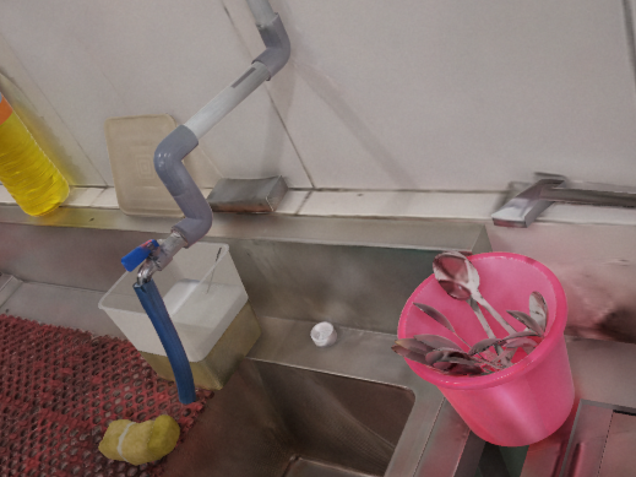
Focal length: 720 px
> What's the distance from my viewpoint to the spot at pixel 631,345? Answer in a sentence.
The camera sees the spot at pixel 631,345 at a depth of 77 centimetres.
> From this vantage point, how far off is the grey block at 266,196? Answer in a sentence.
The distance from the camera to the grey block at 266,196 is 91 centimetres.
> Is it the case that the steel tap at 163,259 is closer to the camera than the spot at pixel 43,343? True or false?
true
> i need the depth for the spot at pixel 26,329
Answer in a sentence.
From where the picture was taken, the spot at pixel 26,329 is about 124 centimetres away.
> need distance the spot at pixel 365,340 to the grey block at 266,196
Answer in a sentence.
In the real scene, the spot at pixel 365,340 and the grey block at 266,196 are separated by 23 centimetres, point to point.
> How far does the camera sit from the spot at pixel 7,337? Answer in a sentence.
The range from the camera to the spot at pixel 7,337 is 125 centimetres.
